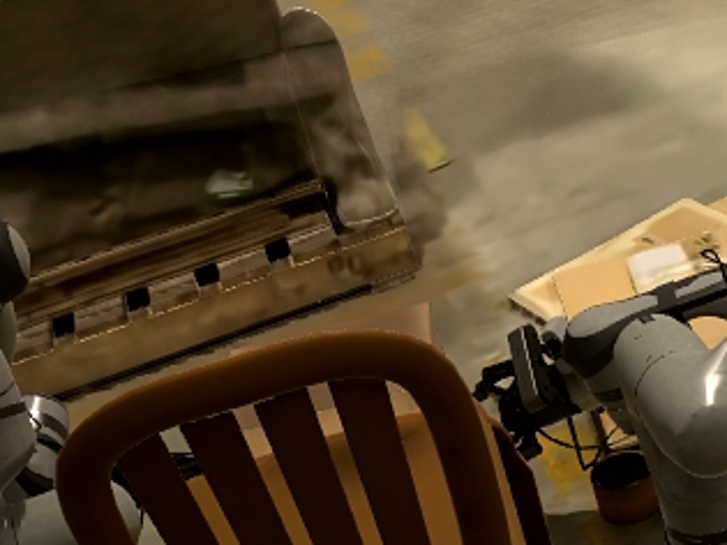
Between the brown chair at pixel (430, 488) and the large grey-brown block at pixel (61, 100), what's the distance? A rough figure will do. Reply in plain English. The segment joining the brown chair at pixel (430, 488) and the large grey-brown block at pixel (61, 100) has a length of 1.4 meters.
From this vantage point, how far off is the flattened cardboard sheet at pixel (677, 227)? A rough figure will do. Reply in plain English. The depth of the flattened cardboard sheet at pixel (677, 227) is 3.0 meters.
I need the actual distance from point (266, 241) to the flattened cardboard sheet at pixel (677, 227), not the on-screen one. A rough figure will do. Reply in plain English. Straight-line distance, point (266, 241) to the flattened cardboard sheet at pixel (677, 227): 0.7 meters.
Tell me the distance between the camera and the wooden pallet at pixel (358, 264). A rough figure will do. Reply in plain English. Looking through the camera, the wooden pallet at pixel (358, 264) is about 3.1 meters away.
